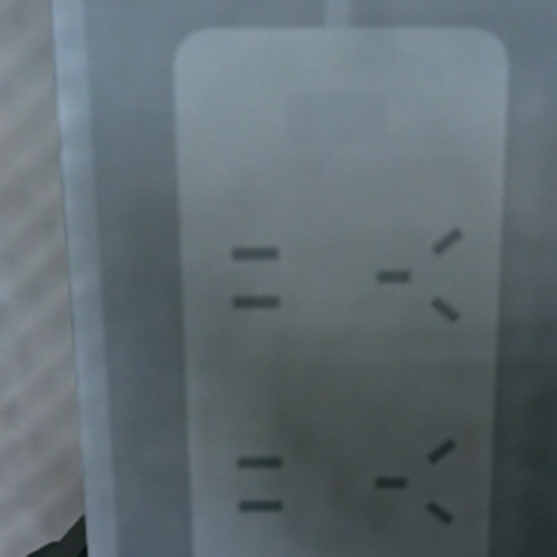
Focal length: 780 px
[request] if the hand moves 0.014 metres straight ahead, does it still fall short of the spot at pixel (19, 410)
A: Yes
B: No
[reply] A
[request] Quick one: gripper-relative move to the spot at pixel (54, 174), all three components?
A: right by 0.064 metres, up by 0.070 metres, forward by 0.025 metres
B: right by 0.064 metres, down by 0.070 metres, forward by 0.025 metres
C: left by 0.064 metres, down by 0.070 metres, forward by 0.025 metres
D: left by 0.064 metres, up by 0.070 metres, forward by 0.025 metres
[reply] D
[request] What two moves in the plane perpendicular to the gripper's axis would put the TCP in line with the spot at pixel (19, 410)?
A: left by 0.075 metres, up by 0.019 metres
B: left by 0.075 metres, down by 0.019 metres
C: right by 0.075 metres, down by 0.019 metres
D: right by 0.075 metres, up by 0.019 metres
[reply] A
